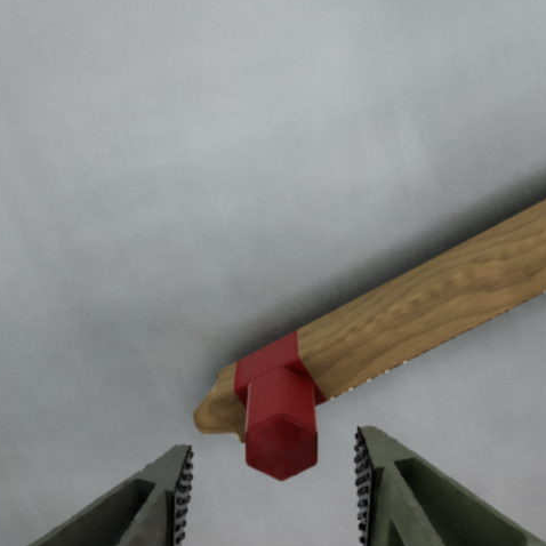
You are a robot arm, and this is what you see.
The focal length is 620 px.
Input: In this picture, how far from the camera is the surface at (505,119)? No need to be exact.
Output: 17 cm
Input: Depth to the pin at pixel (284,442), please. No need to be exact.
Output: 15 cm
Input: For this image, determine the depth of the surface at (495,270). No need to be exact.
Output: 16 cm
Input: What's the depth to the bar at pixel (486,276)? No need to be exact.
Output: 16 cm
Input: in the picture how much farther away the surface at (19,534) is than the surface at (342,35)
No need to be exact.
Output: 6 cm
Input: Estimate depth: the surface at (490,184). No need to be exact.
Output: 17 cm
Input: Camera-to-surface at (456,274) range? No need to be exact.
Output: 16 cm
